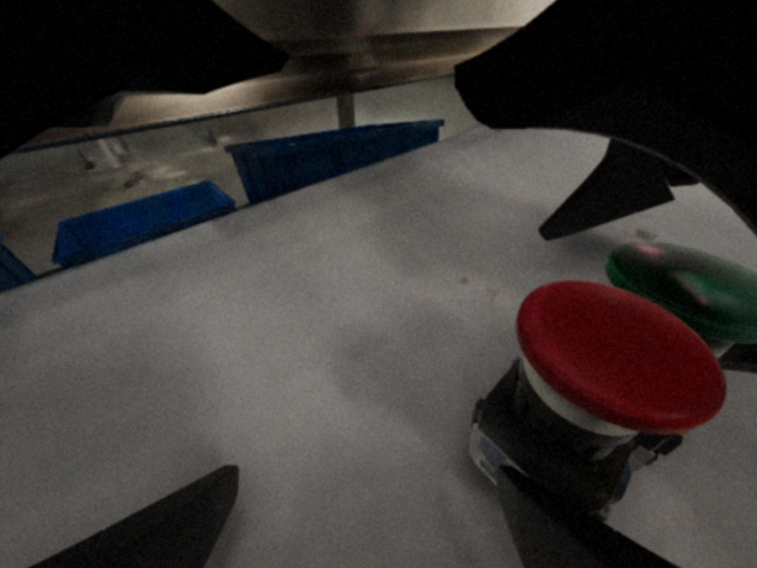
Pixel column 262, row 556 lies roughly 4.5cm from the fingertips.
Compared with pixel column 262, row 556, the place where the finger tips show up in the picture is higher.
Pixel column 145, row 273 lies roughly 19.7cm from the fingertips.
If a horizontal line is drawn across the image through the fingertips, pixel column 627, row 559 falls below it.
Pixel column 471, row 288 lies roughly 12.5cm from the fingertips.
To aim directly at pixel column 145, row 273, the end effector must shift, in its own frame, up.
